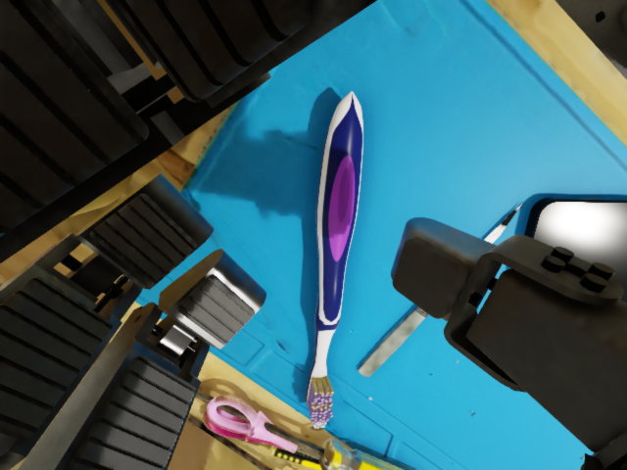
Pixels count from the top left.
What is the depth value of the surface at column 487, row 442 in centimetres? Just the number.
19.6
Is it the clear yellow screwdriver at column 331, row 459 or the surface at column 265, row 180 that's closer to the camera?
surface at column 265, row 180
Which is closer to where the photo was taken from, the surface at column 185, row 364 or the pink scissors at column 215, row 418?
surface at column 185, row 364
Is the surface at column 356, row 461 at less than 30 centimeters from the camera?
Yes.
